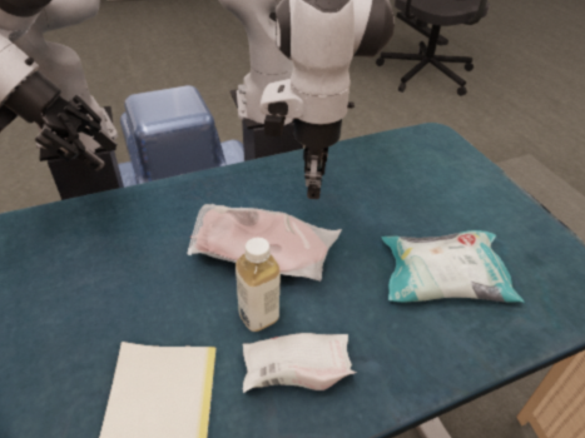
please estimate depth for the translucent zip bag at pixel (x=288, y=245)
[A] 0.876 m [B] 1.401 m
=> [A]
Next, the distance between the spot at (x=301, y=40) and the translucent zip bag at pixel (x=288, y=245).
[A] 0.369 m [B] 0.155 m [C] 0.569 m [D] 0.239 m
=> [A]
Of the two, the spot at (x=120, y=319) and the spot at (x=201, y=134), which one is farther back?
[A] the spot at (x=201, y=134) [B] the spot at (x=120, y=319)
=> [A]
Please tell me the depth of the spot at (x=301, y=40) as seen from the camera.
[A] 0.644 m [B] 0.356 m [C] 1.164 m
=> [A]
Distance of the spot at (x=170, y=91) from camera < 3 m?
[A] Yes [B] No
=> [A]
If I'm looking through this camera, how far away is the spot at (x=321, y=60)?
[A] 0.649 m [B] 0.427 m
=> [A]
